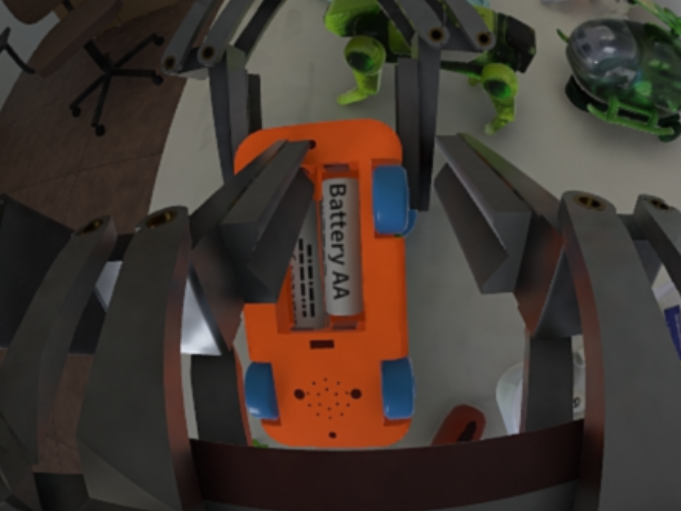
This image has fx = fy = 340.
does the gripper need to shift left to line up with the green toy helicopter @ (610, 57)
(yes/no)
no

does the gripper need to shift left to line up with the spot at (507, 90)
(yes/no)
no

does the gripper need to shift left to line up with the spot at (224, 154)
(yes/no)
yes

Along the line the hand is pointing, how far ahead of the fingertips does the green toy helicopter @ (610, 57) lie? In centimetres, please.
9.1cm

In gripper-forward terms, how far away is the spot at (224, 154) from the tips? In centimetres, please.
1.2cm

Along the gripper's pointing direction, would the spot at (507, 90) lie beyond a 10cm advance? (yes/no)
no

